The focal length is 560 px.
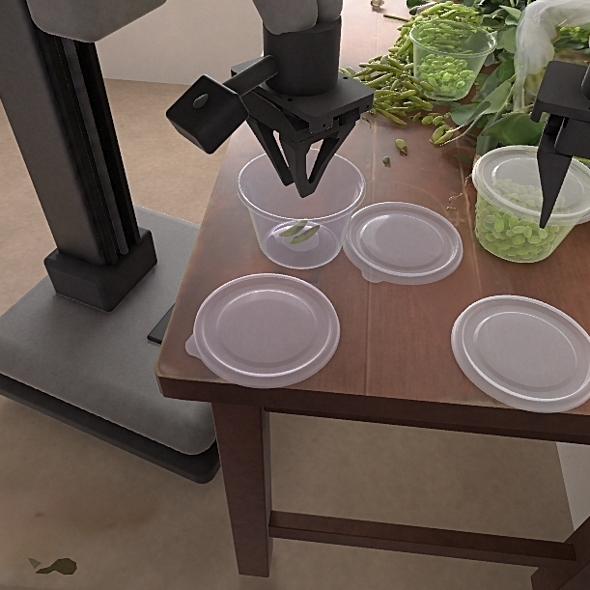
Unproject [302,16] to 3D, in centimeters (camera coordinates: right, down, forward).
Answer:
(0.5, -18.6, 37.6)

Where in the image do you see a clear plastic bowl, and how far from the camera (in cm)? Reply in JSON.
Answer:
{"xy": [462, 51], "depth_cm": 79.5}

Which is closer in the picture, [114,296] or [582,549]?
[582,549]

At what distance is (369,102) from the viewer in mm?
422

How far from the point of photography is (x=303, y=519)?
2.538 ft

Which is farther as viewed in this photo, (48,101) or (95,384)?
(95,384)

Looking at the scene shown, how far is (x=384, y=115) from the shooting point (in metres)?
0.721

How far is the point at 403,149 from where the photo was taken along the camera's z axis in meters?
0.673

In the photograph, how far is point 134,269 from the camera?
3.436ft

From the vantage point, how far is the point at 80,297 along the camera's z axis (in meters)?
1.024

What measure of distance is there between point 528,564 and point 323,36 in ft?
2.416

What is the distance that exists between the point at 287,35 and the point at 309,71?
0.029m

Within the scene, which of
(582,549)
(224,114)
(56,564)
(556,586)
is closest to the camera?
(224,114)

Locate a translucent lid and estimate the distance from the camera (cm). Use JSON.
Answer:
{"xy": [229, 331], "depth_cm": 46.7}

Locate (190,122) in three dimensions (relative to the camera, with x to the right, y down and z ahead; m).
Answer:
(-0.070, -0.116, 0.378)

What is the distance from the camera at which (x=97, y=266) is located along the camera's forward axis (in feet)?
3.229

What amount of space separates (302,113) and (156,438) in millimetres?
656

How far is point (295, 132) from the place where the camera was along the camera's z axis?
416 millimetres

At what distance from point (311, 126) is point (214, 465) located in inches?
26.94
